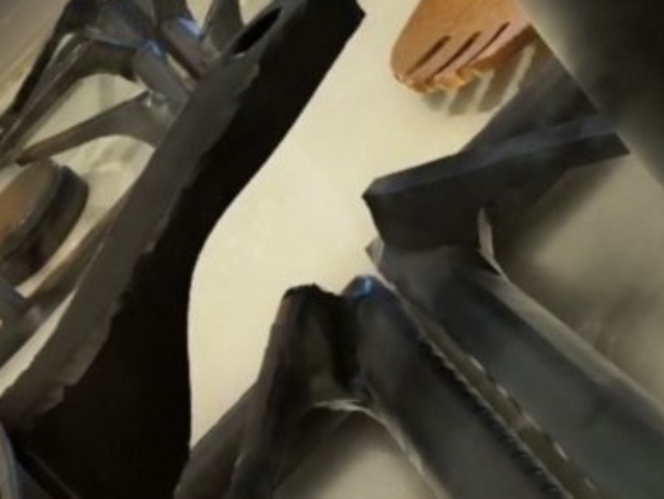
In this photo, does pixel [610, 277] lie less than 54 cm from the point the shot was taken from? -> Yes
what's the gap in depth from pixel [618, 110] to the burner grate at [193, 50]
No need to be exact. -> 31 cm
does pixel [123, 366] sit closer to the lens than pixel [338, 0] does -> Yes
